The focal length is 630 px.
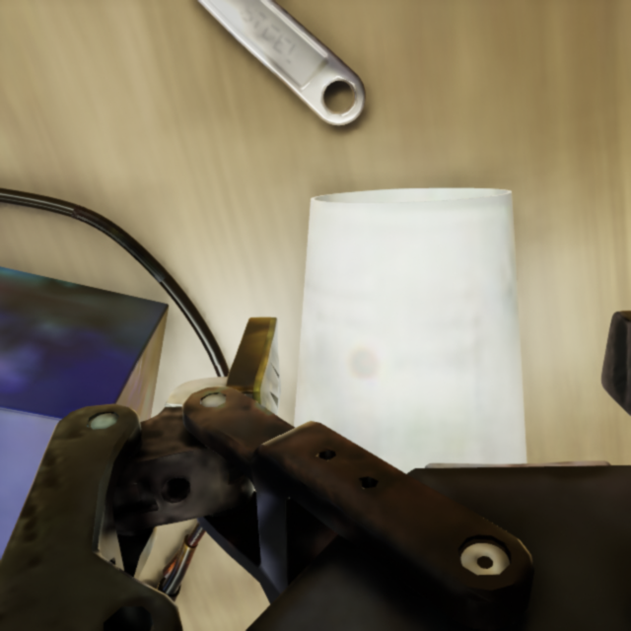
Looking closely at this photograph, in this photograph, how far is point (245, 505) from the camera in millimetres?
120

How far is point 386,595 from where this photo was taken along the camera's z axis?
7.6 centimetres

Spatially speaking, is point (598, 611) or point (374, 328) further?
point (374, 328)

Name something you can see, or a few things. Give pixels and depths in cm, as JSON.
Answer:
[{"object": "black cable", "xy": [18, 196], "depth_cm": 20.9}, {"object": "silver wrench", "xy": [310, 62], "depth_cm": 19.4}]

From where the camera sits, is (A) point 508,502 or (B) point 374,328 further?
(B) point 374,328

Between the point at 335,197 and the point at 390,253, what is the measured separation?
50 mm

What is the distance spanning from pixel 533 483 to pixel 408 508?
25 mm

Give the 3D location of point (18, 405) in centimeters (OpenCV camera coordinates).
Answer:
(-7.4, 2.2, 15.5)

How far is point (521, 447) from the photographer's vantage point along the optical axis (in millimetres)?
184

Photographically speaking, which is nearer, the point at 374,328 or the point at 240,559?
the point at 240,559

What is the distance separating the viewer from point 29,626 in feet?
0.230

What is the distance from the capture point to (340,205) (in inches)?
6.59

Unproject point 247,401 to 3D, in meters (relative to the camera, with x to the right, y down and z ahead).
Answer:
(-0.012, 0.016, 0.112)

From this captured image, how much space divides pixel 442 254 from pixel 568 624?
0.336ft

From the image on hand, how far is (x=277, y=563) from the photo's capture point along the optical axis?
3.92 inches

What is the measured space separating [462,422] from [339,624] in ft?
0.336

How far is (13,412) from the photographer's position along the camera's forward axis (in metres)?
0.153

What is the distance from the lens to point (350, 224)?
16.6 cm
